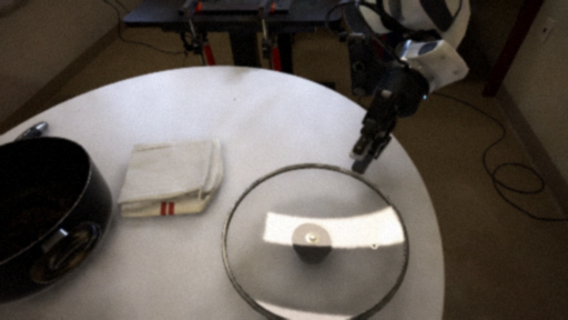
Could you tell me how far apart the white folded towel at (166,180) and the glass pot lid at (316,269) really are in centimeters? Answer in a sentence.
A string stretched from the white folded towel at (166,180) to the glass pot lid at (316,269) would measure 29.9cm.
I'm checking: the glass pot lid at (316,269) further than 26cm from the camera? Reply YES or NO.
YES.
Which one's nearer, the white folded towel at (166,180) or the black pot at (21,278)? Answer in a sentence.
In this photo, of the white folded towel at (166,180) and the black pot at (21,278), the one closer to the camera is the black pot.
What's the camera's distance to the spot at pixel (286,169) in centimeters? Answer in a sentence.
From the lens, the spot at pixel (286,169) is about 50.6cm away.
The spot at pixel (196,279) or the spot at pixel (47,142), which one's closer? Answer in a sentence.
Looking at the spot at pixel (47,142) and the spot at pixel (196,279), what sits nearer the lens is the spot at pixel (196,279).
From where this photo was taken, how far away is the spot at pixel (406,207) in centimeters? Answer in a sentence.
The camera is separated from the spot at pixel (406,207) by 50.5cm.
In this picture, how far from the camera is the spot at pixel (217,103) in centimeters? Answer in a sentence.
The depth of the spot at pixel (217,103) is 73.0cm.
